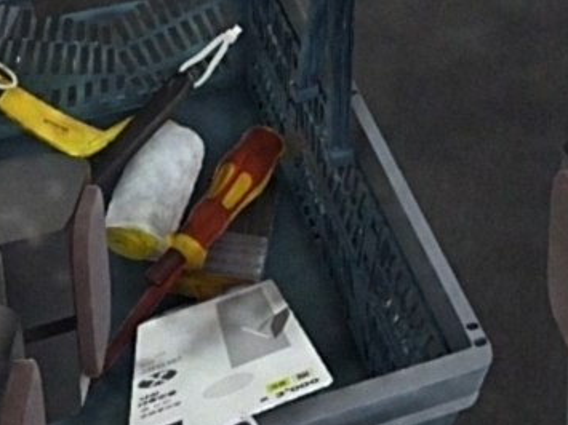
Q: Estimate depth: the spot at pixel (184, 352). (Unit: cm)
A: 43.6 centimetres
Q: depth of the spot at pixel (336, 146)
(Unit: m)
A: 0.447 metres
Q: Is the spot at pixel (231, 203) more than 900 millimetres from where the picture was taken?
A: no
